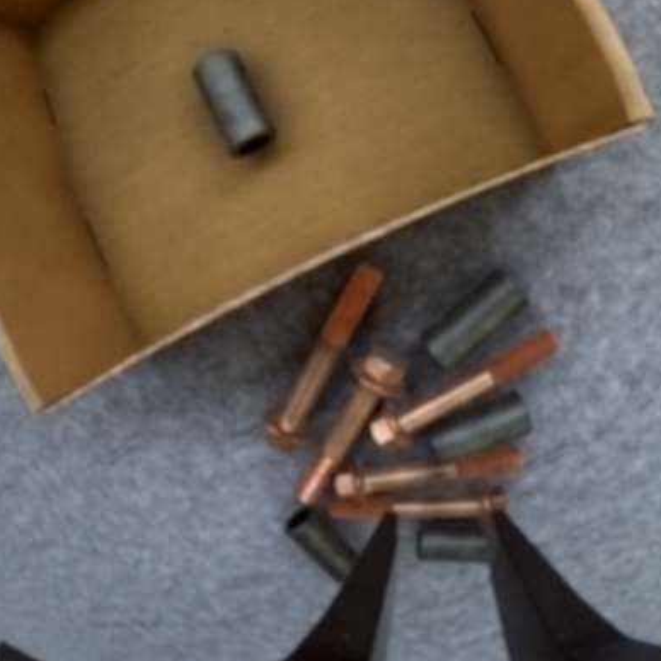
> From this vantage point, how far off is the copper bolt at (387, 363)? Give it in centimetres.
13.7 cm
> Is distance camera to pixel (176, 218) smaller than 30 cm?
yep
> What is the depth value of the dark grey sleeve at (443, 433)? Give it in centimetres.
14.2 cm
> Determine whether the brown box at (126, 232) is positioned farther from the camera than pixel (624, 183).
yep
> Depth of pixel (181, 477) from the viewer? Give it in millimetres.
186 mm
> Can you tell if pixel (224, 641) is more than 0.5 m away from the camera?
nope
